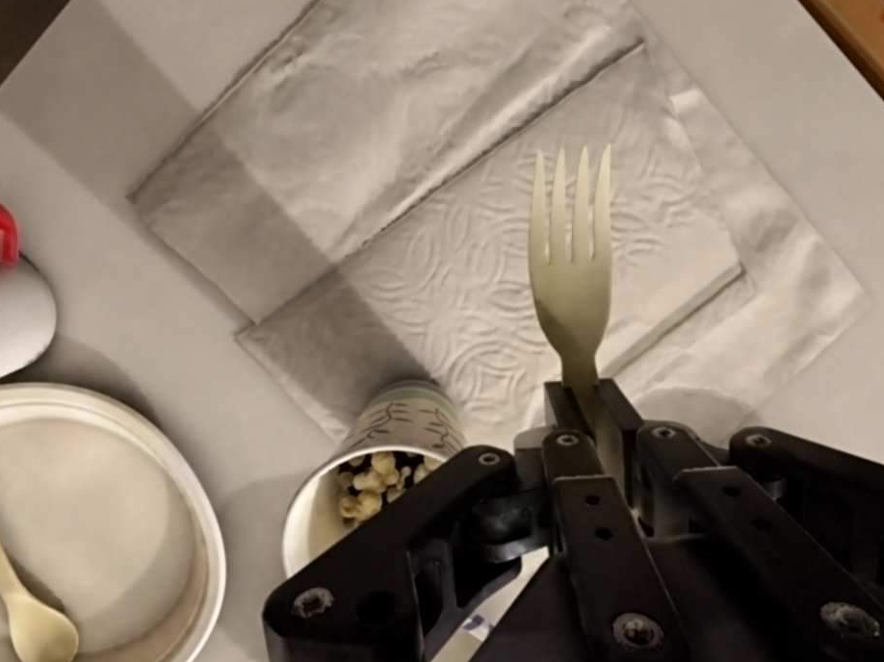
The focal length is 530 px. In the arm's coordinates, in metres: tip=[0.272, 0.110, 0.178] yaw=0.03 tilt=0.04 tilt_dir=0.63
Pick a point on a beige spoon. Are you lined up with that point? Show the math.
Beige spoon: at (53, 647)
Going straight down, the gripper lands at: (519, 309)
Offset right in the image ≈ -0.312 m
Offset up in the image ≈ -0.198 m
Image right, in the arm's axes = (cos(yaw), sin(yaw)) = (cos(0.03), sin(0.03)) = (1.000, 0.030)
Image up, in the arm's axes = (-sin(yaw), cos(yaw)) = (-0.030, 1.000)
Move = offset right × image right + offset up × image up = -0.312 × (1.000, 0.030) + (-0.198) × (-0.030, 1.000) = (-0.306, -0.207) m
New position = tip + move = (0.272, 0.110) + (-0.306, -0.207) = (-0.034, -0.097) m
Length of the move = √((-0.306)² + (-0.207)²) = 0.369 m
Lined up (within 0.02 m)? 0.369 ≥ 0.02, so no
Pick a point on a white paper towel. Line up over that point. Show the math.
White paper towel: at (533, 22)
Going straight down, the gripper lands at: (519, 309)
Offset right in the image ≈ 0.017 m
Offset up in the image ≈ 0.161 m
Image right, in the arm's axes = (cos(yaw), sin(yaw)) = (cos(0.03), sin(0.03)) = (1.000, 0.030)
Image up, in the arm's axes = (-sin(yaw), cos(yaw)) = (-0.030, 1.000)
Move = offset right × image right + offset up × image up = 0.017 × (1.000, 0.030) + 0.161 × (-0.030, 1.000) = (0.012, 0.162) m
New position = tip + move = (0.272, 0.110) + (0.012, 0.162) = (0.284, 0.272) m
Length of the move = √(0.012² + 0.162²) = 0.162 m
Already lined up (within 0.02 m)? 0.162 ≥ 0.02, so no
